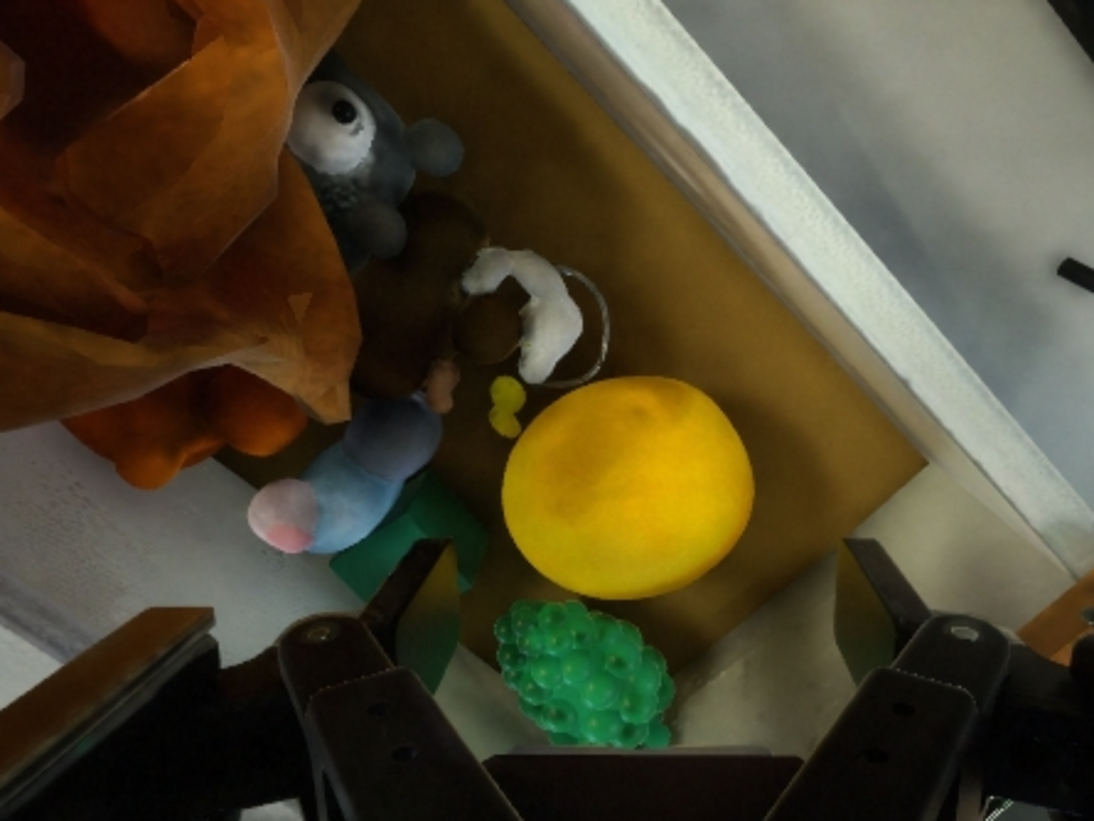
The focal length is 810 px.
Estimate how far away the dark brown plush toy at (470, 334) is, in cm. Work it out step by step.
Actual span ≈ 5.4 cm
Edge pixels: (364, 266), (552, 388)
Span in pixels = √((552 − 364)² + (388 − 266)²) = 224 px
Depth = focal length × actual span ÷ span in pixels = 810 × 5.4 ÷ 224 = 19.5 cm
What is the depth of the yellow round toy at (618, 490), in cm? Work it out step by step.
Actual span ≈ 6.2 cm
Edge pixels: (509, 527), (744, 449)
Span in pixels = √((744 − 509)² + (527 − 449)²) = 248 px
Depth = focal length × actual span ÷ span in pixels = 810 × 6.2 ÷ 248 = 20.2 cm
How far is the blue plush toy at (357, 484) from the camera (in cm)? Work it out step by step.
Actual span ≈ 2.4 cm
Edge pixels: (327, 447), (383, 516)
Span in pixels = √((383 − 327)² + (516 − 447)²) = 89 px
Depth = focal length × actual span ÷ span in pixels = 810 × 2.4 ÷ 89 = 21.8 cm
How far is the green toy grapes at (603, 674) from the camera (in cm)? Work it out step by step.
Actual span ≈ 5.1 cm
Edge pixels: (502, 668), (670, 678)
Span in pixels = √((670 − 502)² + (678 − 668)²) = 168 px
Depth = focal length × actual span ÷ span in pixels = 810 × 5.1 ÷ 168 = 24.6 cm
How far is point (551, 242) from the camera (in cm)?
22.5
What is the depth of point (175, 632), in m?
0.103
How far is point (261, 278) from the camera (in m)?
0.166
